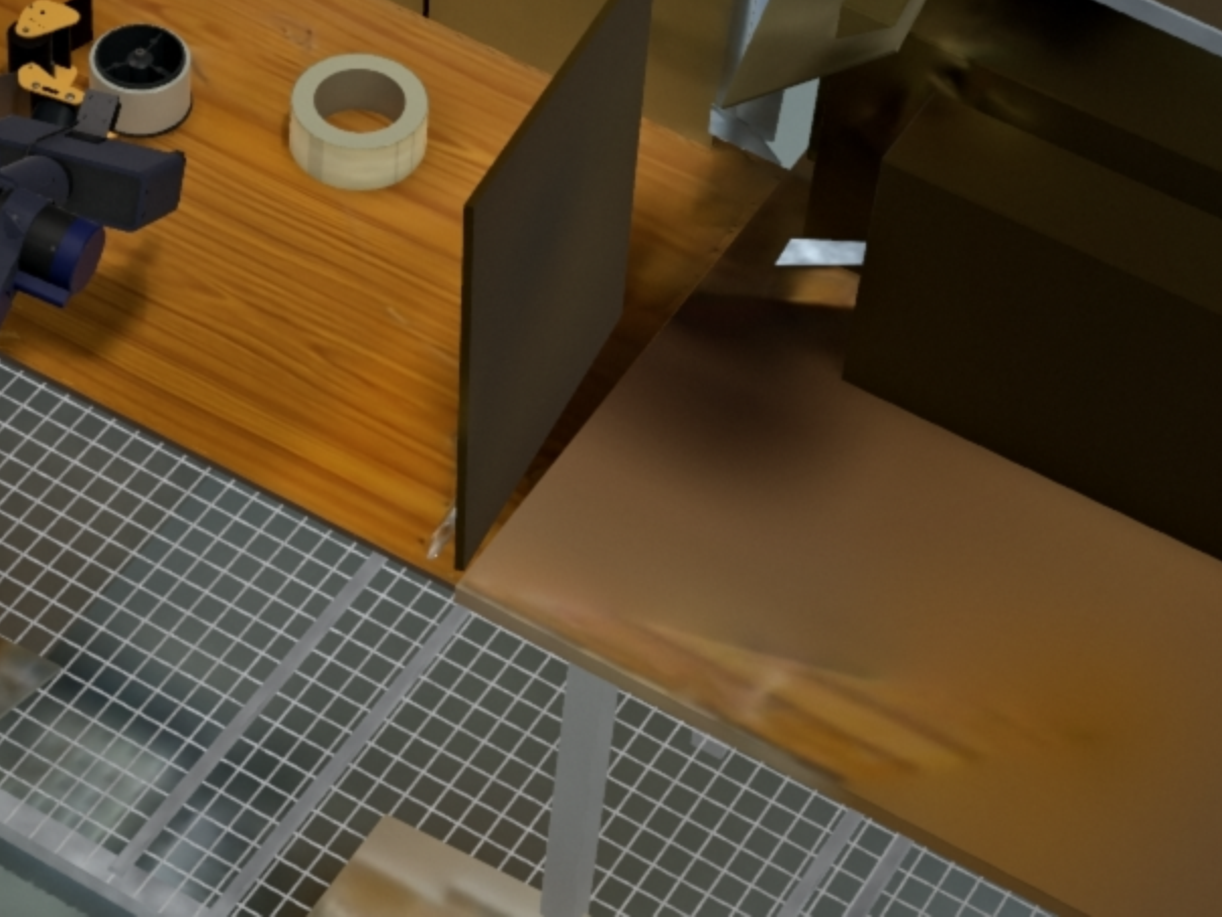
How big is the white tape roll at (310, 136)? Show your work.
Actual size ≈ 11.1 cm
Edges: (291, 117), (426, 125)
Apparent size = √((426 − 291)² + (125 − 117)²) = 135 px
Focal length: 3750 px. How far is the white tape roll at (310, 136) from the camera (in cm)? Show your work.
Depth = focal length × actual size / apparent size = 3750 × 11.1 / 135 = 308.3 cm
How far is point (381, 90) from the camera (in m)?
3.141
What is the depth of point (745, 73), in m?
2.941
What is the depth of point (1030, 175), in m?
2.800
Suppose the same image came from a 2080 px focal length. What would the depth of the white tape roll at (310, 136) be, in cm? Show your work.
Depth = focal length × actual size / apparent size = 2080 × 11.1 / 135 = 171.0 cm
